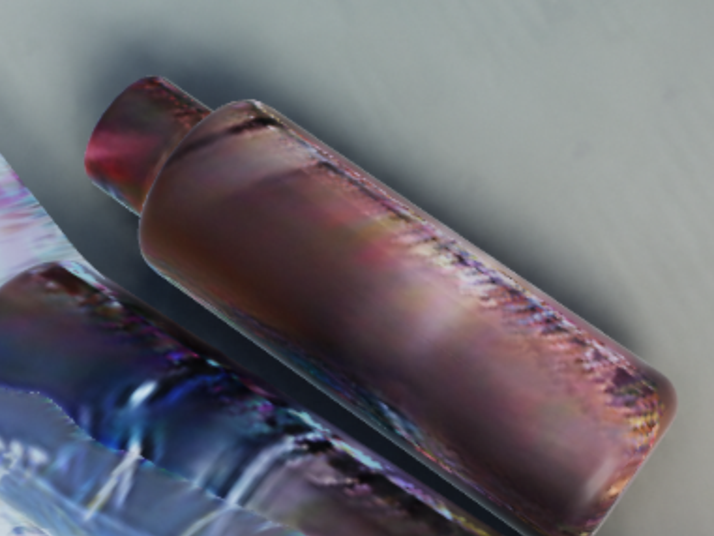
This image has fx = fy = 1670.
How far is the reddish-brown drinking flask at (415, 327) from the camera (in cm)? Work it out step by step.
Physical span ≈ 18.1 cm
Opposite edges: (107, 107), (631, 481)
Apparent span = √((631 − 107)² + (481 − 107)²) = 644 px
Distance from the camera = focal length × physical span ÷ apparent span = 1670 × 18.1 ÷ 644 = 46.9 cm
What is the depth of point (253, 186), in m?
0.458
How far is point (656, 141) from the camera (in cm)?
50.0
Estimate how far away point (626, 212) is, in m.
0.499
